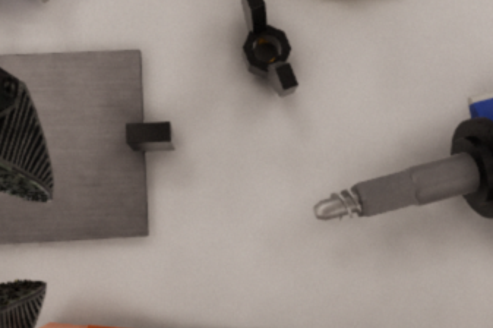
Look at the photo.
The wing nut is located 15.8 centimetres from the end effector's fingertips.
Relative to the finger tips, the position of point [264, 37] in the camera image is higher.
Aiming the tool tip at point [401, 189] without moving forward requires 14.8 centimetres to the right and 2.5 centimetres up.
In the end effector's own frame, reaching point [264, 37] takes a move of 8.3 centimetres to the right, 11.1 centimetres up and 8.7 centimetres forward.
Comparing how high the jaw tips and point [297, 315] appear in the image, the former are higher.
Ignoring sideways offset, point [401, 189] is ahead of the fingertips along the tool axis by 6.2 centimetres.
